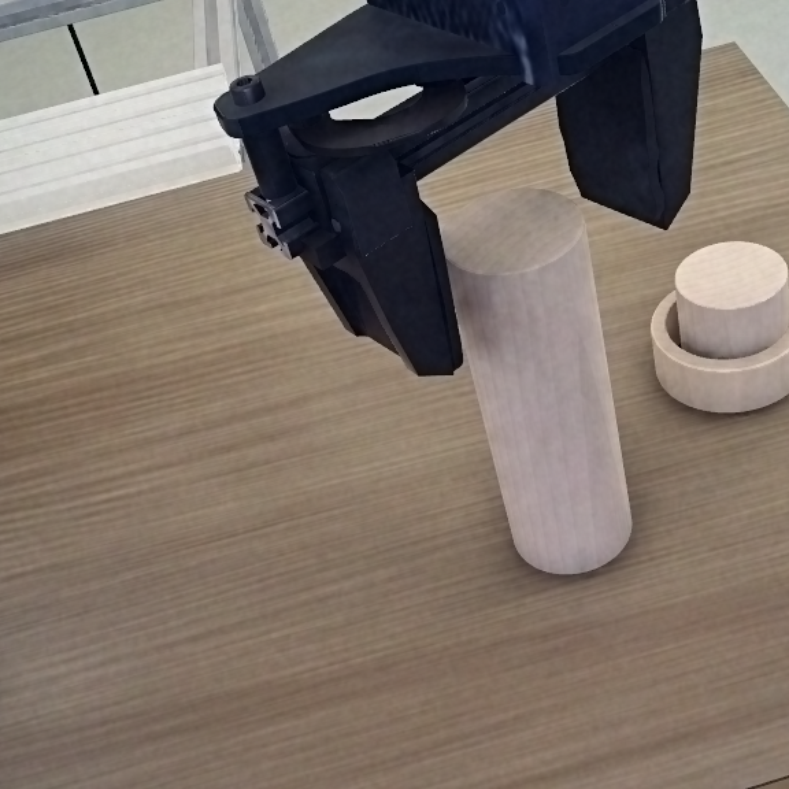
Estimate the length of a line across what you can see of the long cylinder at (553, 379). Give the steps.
Physical size ≈ 2.9 cm
Edge pixels: (476, 394), (607, 369)
Size in pixels = √((607 − 476)² + (394 − 369)²) = 133 px
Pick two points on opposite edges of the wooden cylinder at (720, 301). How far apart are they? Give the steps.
Physical size ≈ 2.9 cm
Edge pixels: (676, 306), (788, 294)
Size in pixels = √((788 − 676)² + (306 − 294)²) = 113 px
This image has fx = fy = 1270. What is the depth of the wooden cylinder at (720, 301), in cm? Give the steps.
Depth = focal length × physical size ÷ size in pixels = 1270 × 2.9 ÷ 113 = 32.6 cm
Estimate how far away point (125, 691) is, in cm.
30.2
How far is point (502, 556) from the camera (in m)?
0.312
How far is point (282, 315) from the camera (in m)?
0.405
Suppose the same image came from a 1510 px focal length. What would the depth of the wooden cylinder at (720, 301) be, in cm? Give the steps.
Depth = focal length × physical size ÷ size in pixels = 1510 × 2.9 ÷ 113 = 38.8 cm
